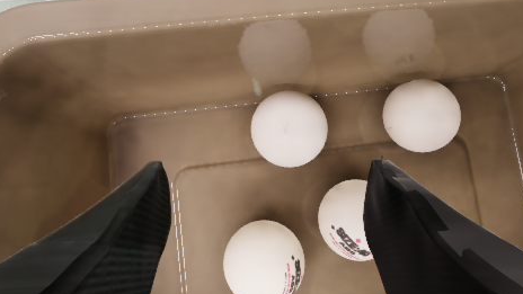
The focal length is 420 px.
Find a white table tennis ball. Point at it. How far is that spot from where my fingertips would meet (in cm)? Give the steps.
Where the fingertips would meet: pixel (273, 185), depth ≈ 11.9 cm
White table tennis ball: pixel (293, 139), depth ≈ 20.1 cm
Ahead = object depth − fingertip depth = 20.1 − 11.9 = 8.2 cm
Right of the fingertips ≈ 1.1 cm
Down from the fingertips ≈ -0.5 cm
Total distance = √(ahead² + right² + down²) = √(8.2² + 1.1² + (-0.5)²) = 8.3 cm
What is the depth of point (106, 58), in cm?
16.6
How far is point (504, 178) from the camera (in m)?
0.253
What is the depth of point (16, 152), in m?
0.155
